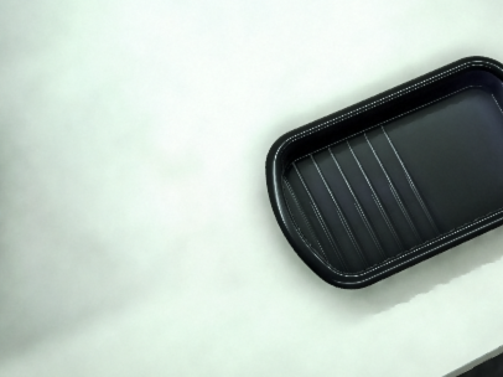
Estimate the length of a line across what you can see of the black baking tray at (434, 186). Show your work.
Real size ≈ 15.2 cm
Edges: (381, 93), (448, 250)
Size in pixels = √((448 − 381)² + (250 − 93)²) = 171 px
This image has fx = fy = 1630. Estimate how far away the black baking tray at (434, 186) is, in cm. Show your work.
Depth = focal length × real size ÷ size in pixels = 1630 × 15.2 ÷ 171 = 144.9 cm
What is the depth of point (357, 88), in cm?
145.6
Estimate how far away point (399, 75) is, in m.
1.464
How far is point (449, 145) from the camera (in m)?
1.433
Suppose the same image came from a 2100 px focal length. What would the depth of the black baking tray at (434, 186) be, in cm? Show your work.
Depth = focal length × real size ÷ size in pixels = 2100 × 15.2 ÷ 171 = 186.7 cm
